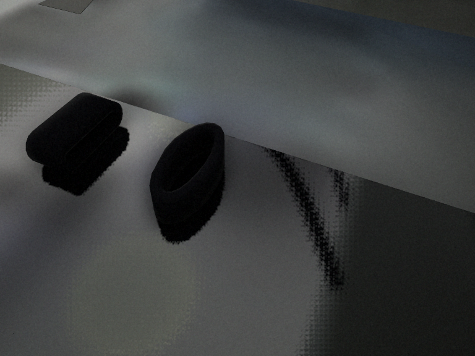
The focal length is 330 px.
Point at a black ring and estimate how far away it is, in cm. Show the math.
Location: (91, 128)
Opposite edges: (40, 163), (106, 98)
Size in pixels = sqrt((106 - 40)^2 + (163 - 98)^2) = 93 px
Actual size: about 3.6 cm
Distance from the camera = focal length * actual size / size in pixels = 330 * 3.6 / 93 = 12.8 cm
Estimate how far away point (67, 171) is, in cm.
12.1
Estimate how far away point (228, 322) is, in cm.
9.2
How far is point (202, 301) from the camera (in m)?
0.095
